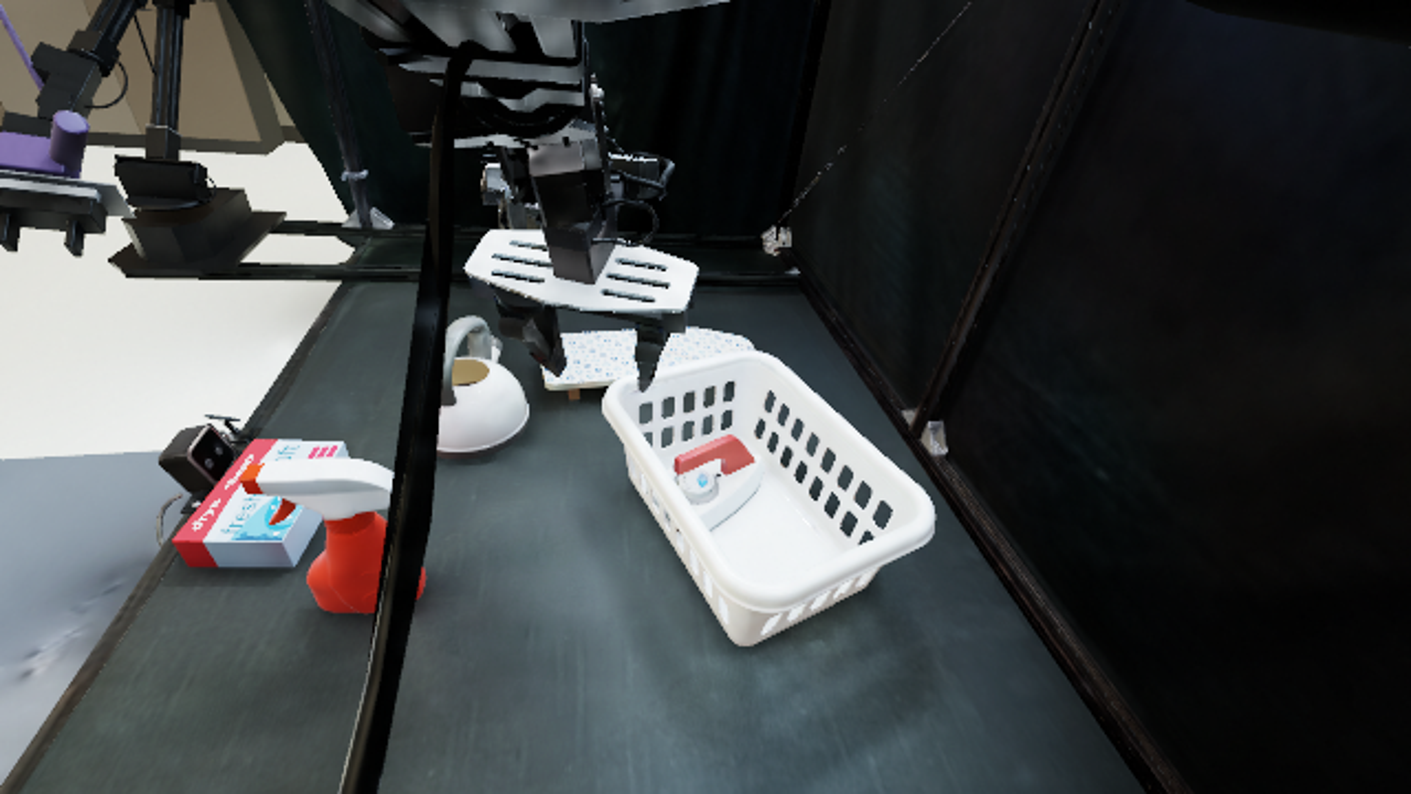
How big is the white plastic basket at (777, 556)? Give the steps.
True span ≈ 26.7 cm
Edge pixels: (699, 359), (847, 597)
Span in pixels = √((847 - 699)² + (597 - 359)²) = 280 px
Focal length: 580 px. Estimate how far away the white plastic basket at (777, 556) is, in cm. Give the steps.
Distance from the camera = focal length × true span / span in pixels = 580 × 26.7 / 280 = 55.3 cm
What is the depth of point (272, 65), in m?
0.903
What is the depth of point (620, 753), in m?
0.403
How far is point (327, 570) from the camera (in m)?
0.429
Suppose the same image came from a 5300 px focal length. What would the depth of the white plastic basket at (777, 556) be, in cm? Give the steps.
Distance from the camera = focal length × true span / span in pixels = 5300 × 26.7 / 280 = 505.4 cm
